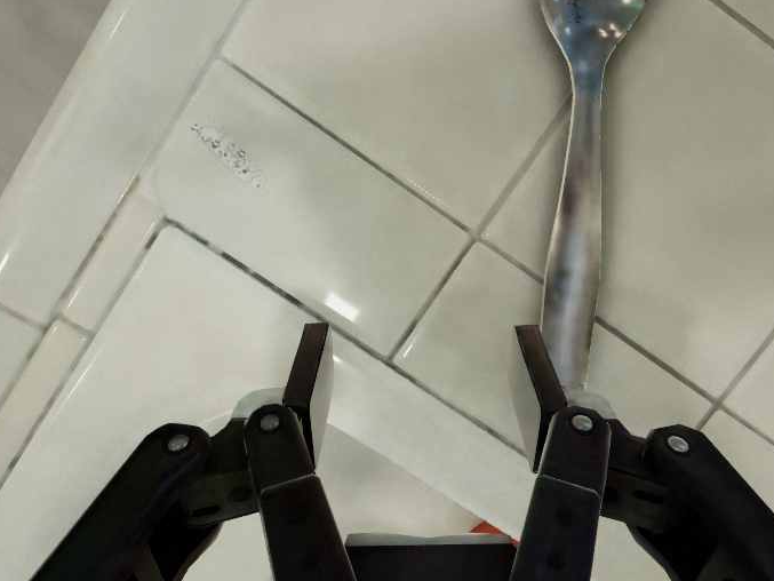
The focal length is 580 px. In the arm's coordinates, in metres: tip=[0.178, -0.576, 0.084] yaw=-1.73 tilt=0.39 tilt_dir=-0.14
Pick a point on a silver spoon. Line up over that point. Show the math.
Silver spoon: pixel (607, 4)
Spot straight below the gripper: (419, 317)
Offset right in the image ≈ 0.063 m
Offset up in the image ≈ 0.108 m
Image right, in the arm's axes = (cos(yaw), sin(yaw)) = (cos(-1.73), sin(-1.73)) = (-0.159, -0.987)
Image up, in the arm's axes = (-sin(yaw), cos(yaw)) = (0.987, -0.159)
Move = offset right * image right + offset up * image up = 0.063 * (-0.159, -0.987) + 0.108 * (0.987, -0.159) = (0.097, -0.079) m
Goal = tip + move = (0.178, -0.576) + (0.097, -0.079) = (0.275, -0.655) m
Length of the move = sqrt(0.097^2 + (-0.079)^2) = 0.125 m
Lined up to begin with (within 0.02 m)? 0.125 >= 0.02, so no
